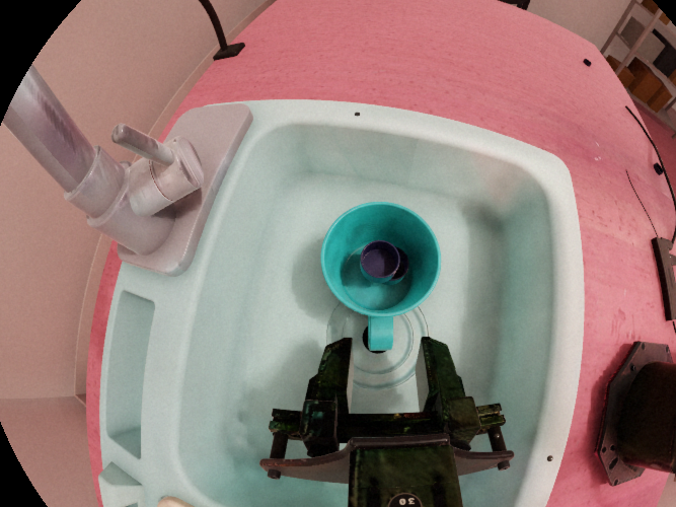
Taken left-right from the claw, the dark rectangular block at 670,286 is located 366 mm to the right.
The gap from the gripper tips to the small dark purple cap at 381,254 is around 60 mm.
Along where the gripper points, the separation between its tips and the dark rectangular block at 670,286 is 53 mm.
